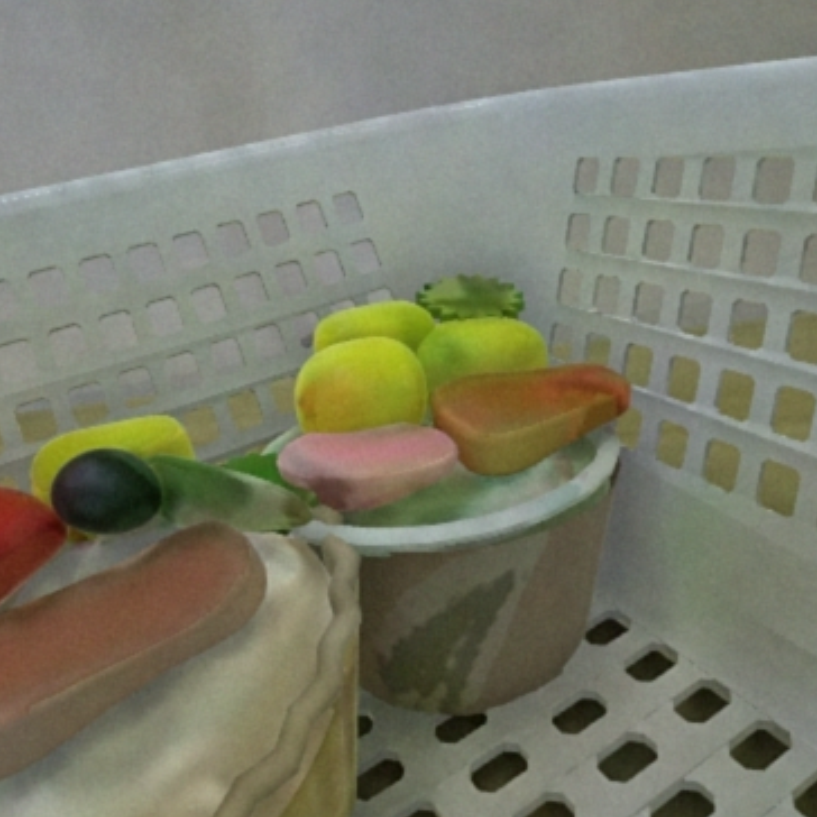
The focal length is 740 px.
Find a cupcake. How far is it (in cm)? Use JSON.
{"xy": [515, 452], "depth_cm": 11.9}
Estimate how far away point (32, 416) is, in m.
0.33
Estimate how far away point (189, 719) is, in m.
0.08
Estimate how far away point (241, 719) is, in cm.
8.4
